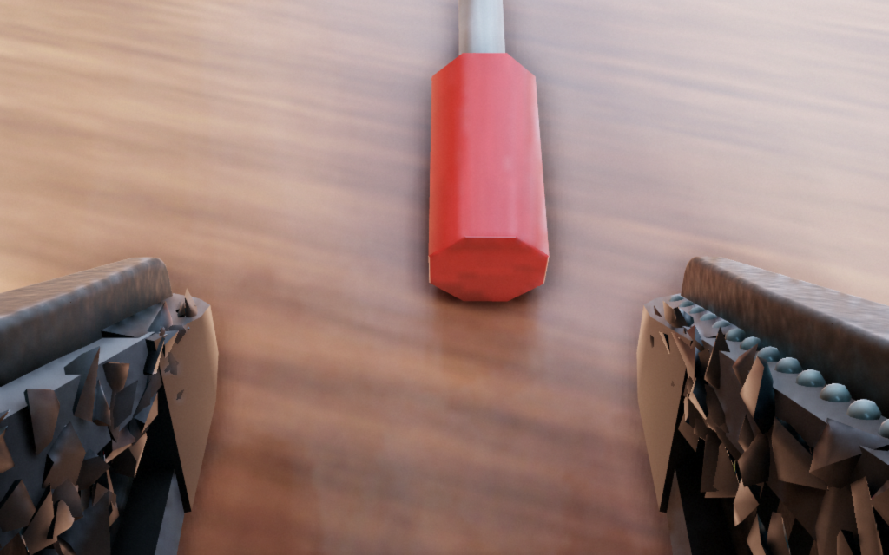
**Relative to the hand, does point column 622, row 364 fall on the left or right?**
right

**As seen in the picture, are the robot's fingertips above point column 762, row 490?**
yes

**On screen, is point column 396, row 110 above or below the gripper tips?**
above

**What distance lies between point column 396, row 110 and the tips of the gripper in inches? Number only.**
2

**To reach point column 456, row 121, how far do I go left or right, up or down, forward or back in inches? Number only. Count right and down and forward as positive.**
+0, +0, +1

